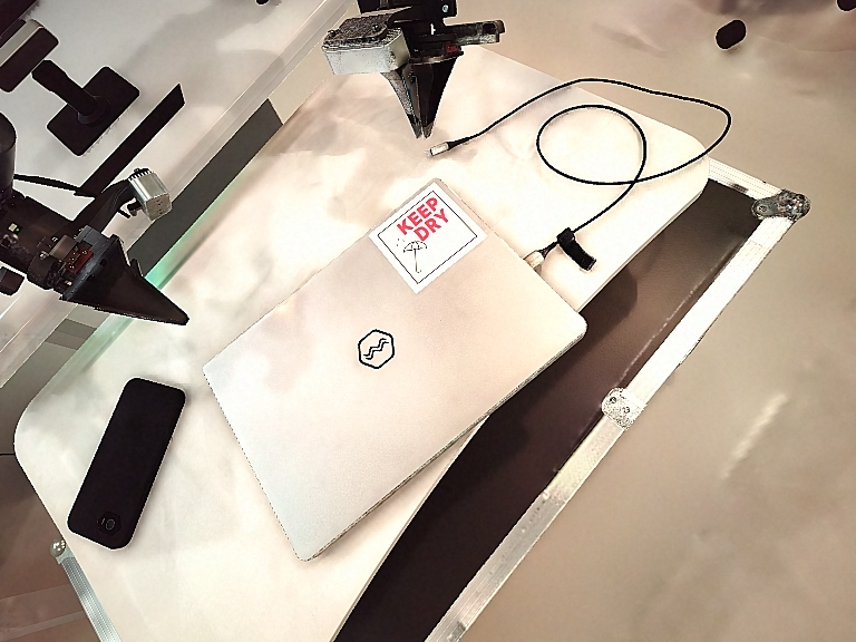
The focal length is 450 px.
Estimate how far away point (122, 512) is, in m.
0.459
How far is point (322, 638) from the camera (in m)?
0.385
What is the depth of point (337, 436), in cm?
41.5
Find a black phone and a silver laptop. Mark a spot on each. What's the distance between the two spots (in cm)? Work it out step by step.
Black phone: pixel (119, 479), depth ≈ 47.1 cm
Silver laptop: pixel (407, 353), depth ≈ 42.4 cm
Offset across the image ≈ 32.9 cm
Depth offset = 47.1 − 42.4 = 4.7 cm
Straight-line distance = √(offset across the image² + depth offset²) = √(32.9² + 4.7²) = 33.2 cm
